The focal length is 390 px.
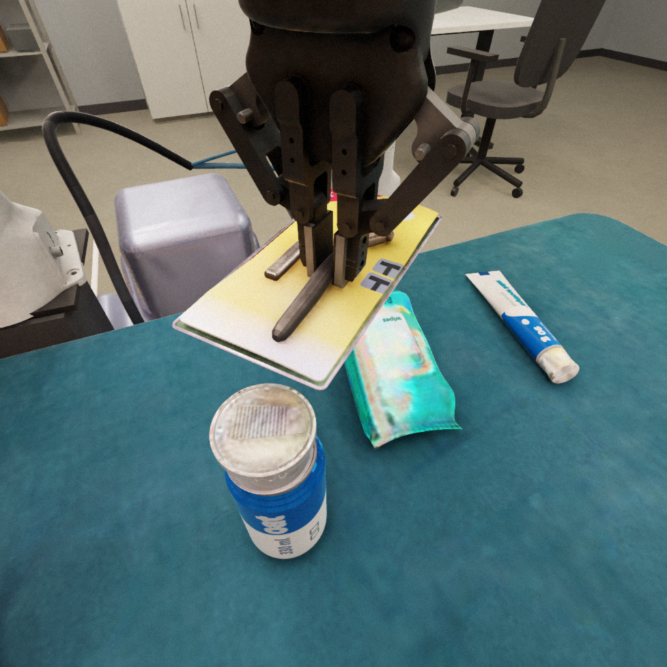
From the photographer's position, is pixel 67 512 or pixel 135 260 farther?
pixel 135 260

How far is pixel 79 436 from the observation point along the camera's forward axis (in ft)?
1.250

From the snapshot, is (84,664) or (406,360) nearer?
(84,664)

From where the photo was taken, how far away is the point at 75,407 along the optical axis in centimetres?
40.5

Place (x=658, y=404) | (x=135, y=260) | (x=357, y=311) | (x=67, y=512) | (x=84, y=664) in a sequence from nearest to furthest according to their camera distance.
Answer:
(x=357, y=311) → (x=84, y=664) → (x=67, y=512) → (x=658, y=404) → (x=135, y=260)

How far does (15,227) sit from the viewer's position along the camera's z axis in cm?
46.7

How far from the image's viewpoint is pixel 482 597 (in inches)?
11.37

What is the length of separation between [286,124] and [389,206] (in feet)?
0.193

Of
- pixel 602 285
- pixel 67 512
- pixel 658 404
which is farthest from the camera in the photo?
pixel 602 285

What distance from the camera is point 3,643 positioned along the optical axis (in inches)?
10.61

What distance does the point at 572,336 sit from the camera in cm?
47.9

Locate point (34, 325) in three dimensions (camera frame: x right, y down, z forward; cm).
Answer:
(-38.2, -1.0, 49.7)

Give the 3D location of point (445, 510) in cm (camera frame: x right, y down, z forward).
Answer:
(9.6, 15.1, 33.3)

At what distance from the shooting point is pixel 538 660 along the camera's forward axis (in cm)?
26.4

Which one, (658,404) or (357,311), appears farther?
(658,404)

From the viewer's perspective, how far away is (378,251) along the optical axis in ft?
0.878

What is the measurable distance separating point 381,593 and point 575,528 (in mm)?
171

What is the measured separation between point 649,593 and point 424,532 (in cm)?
16.7

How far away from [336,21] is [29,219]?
0.547 metres

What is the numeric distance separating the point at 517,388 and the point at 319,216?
1.045 feet

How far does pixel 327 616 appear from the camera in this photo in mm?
281

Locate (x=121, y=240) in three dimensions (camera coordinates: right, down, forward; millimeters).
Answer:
(-322, -142, 592)

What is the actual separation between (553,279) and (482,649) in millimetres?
466
